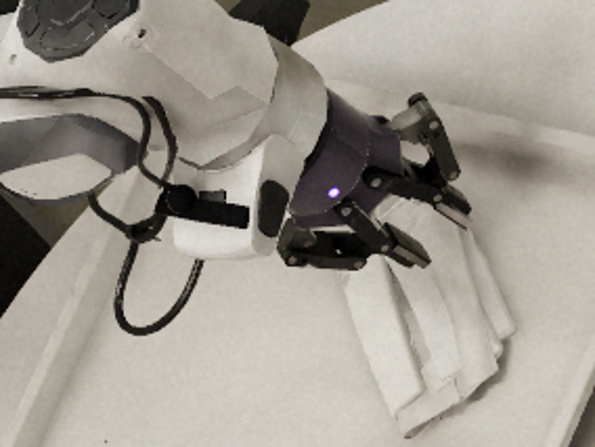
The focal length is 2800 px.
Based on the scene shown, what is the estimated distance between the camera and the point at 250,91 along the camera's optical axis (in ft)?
5.13

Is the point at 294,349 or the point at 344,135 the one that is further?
the point at 294,349

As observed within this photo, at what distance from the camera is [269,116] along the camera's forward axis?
157.4 centimetres

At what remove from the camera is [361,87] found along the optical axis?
1.87 m

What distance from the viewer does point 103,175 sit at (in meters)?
1.58

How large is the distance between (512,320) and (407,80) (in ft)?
0.73

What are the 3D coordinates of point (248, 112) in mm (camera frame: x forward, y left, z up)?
(1567, 28, 62)

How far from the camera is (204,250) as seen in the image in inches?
63.03

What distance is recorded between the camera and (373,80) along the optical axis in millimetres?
1910

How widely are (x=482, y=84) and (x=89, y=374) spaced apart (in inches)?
13.74

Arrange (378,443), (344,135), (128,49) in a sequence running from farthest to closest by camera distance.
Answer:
(378,443) > (344,135) > (128,49)

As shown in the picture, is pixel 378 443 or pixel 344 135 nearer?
pixel 344 135

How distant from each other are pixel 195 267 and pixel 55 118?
14.6 centimetres

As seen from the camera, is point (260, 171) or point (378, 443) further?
point (378, 443)

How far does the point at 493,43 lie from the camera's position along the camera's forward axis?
1.86 metres

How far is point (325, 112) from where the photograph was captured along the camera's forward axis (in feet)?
5.28

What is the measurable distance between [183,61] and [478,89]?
1.229 feet

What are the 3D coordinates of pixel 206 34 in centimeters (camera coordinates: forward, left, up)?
(153.2, 5.0, 10.3)

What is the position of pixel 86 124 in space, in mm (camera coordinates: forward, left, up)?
(1547, 116, 54)

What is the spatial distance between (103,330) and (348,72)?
25.0 cm

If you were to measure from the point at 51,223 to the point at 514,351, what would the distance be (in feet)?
4.89

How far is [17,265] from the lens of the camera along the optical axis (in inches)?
119.53

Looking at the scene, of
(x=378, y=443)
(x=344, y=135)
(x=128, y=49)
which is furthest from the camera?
(x=378, y=443)
